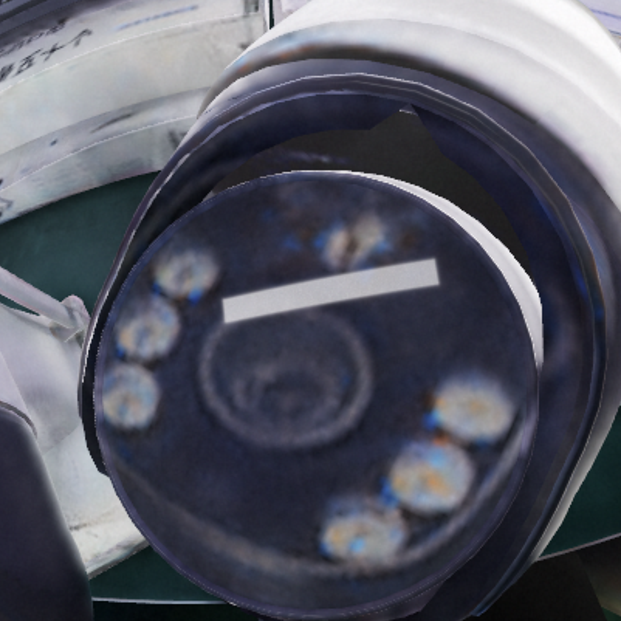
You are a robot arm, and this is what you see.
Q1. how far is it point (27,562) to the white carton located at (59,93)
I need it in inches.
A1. 9.0 inches

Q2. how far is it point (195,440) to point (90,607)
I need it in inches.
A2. 3.6 inches

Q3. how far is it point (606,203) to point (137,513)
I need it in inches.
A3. 3.1 inches

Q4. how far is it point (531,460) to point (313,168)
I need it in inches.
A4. 2.6 inches

